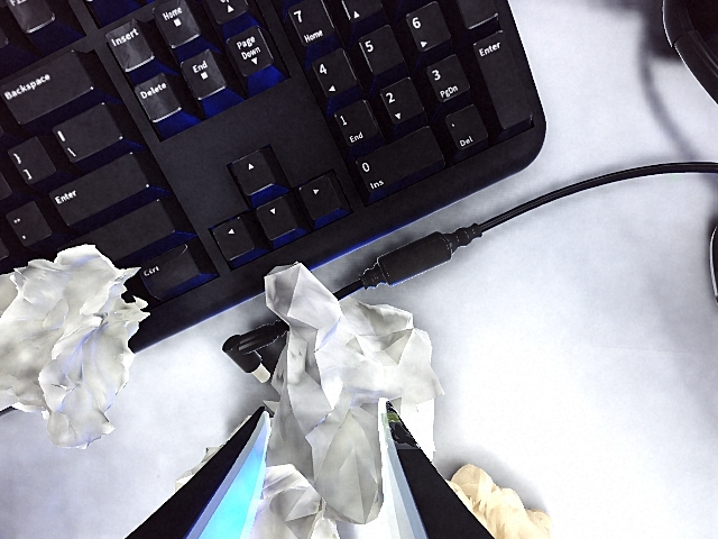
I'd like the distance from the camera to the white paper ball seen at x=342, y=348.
Roughly 94 millimetres.
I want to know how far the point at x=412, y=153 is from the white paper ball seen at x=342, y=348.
Roughly 78 millimetres.
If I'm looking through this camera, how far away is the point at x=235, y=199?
Roughly 113 millimetres.
